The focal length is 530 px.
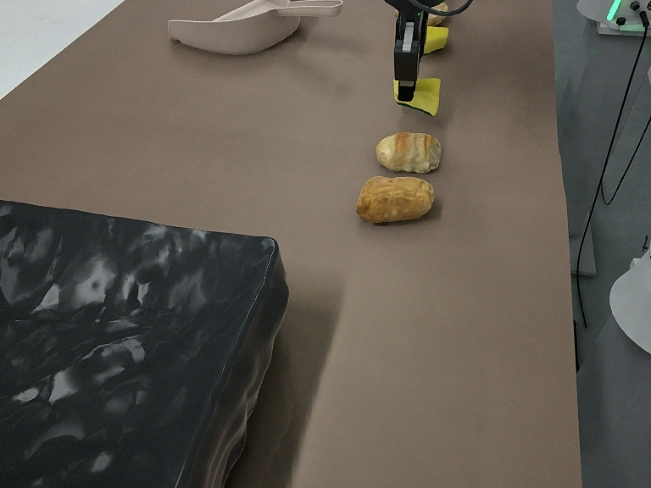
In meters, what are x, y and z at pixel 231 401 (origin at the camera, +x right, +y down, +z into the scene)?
(-0.062, 0.104, 0.348)

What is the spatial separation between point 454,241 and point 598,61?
0.858m

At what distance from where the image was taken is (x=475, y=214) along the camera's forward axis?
578mm

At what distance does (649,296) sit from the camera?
0.560m

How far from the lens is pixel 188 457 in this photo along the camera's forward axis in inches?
11.88

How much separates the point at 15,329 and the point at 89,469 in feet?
0.504

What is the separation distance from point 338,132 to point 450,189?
178 mm

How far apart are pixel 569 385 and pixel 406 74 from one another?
1.257ft

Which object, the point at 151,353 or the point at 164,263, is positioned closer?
the point at 151,353

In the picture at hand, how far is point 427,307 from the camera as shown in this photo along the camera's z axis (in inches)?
19.65

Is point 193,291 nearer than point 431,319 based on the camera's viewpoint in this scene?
Yes

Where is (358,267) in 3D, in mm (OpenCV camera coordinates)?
(33, 24, 538)

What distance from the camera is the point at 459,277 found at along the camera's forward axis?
52.1cm

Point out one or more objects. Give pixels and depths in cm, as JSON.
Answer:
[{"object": "beige dustpan", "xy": [257, 21], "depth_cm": 81.0}]

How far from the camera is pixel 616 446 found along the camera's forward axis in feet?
2.362

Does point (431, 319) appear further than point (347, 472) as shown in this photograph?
Yes

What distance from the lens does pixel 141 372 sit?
380 millimetres

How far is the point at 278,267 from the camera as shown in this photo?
411 millimetres
